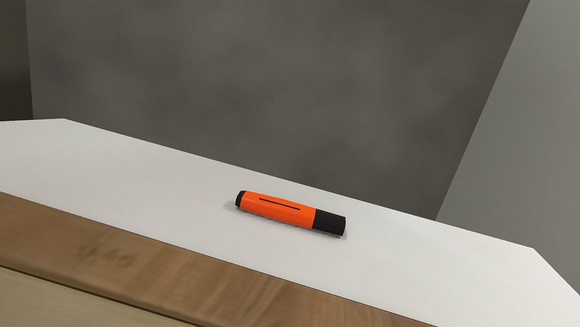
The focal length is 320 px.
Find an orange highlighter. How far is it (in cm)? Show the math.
Position in the image: (334, 224)
Endpoints: (268, 206), (345, 226)
Span in pixels = sqrt((345 - 268)^2 + (226 - 206)^2) = 80 px
Actual span: about 8.2 cm
Depth = focal length * actual span / span in pixels = 320 * 8.2 / 80 = 32.8 cm
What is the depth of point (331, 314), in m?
0.23
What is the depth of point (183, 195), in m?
0.34
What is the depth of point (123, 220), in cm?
28.2
